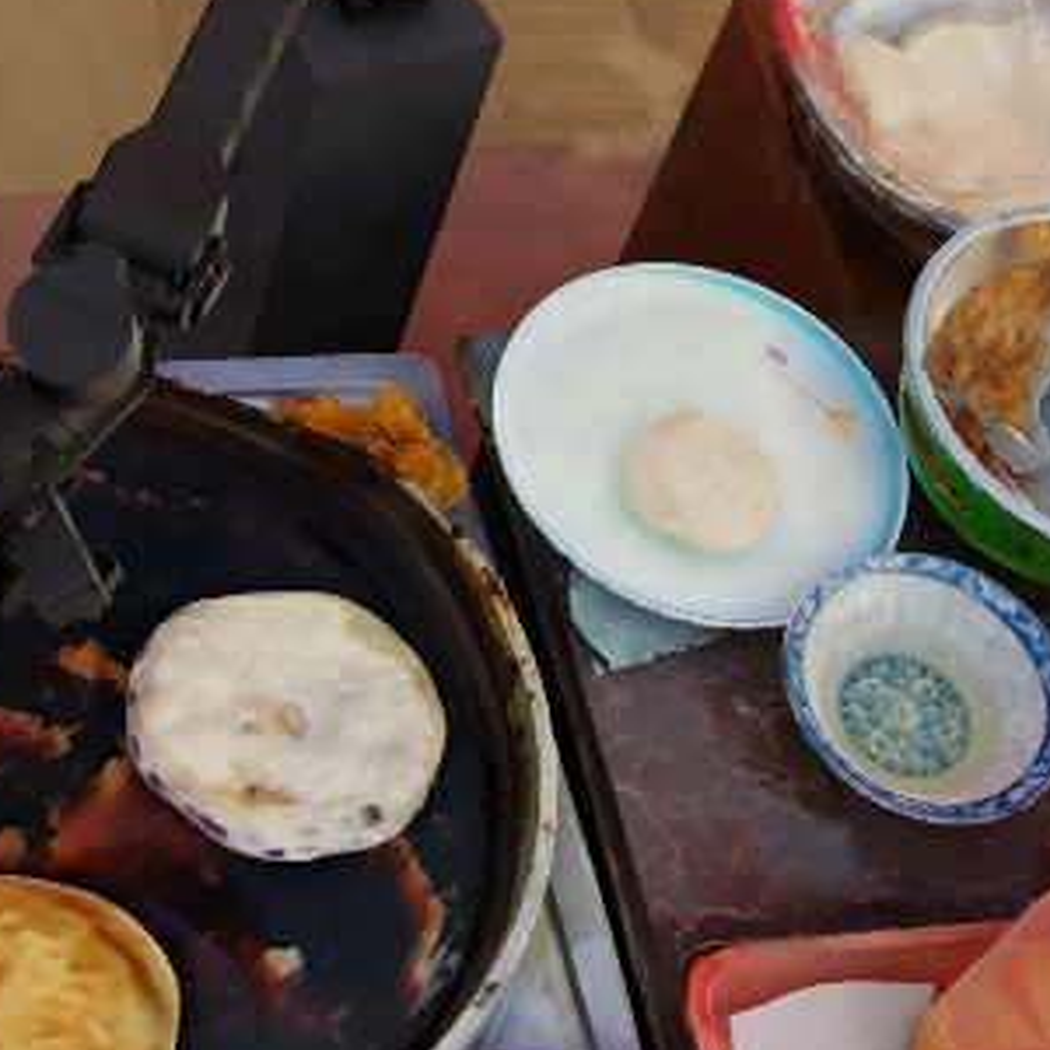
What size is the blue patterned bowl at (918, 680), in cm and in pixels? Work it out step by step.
Real span ≈ 17.7 cm
Edges: (819, 578), (1039, 797)
Span in pixels = √((1039 - 819)² + (797 - 578)²) = 310 px
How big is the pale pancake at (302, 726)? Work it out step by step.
Real span ≈ 17.6 cm
Edges: (126, 726), (443, 726)
Span in pixels = 443 - 126 = 317 px
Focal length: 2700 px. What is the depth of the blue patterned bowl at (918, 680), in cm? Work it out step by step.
Depth = focal length × real span / span in pixels = 2700 × 17.7 / 310 = 154.2 cm
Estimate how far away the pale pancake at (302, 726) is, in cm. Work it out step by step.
Depth = focal length × real span / span in pixels = 2700 × 17.6 / 317 = 149.9 cm
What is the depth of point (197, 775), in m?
1.440
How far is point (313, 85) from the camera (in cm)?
175.2
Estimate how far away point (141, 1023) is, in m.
1.346
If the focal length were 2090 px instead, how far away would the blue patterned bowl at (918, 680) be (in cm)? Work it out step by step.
Depth = focal length × real span / span in pixels = 2090 × 17.7 / 310 = 119.3 cm
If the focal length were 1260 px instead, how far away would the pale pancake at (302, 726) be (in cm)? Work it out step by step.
Depth = focal length × real span / span in pixels = 1260 × 17.6 / 317 = 70.0 cm
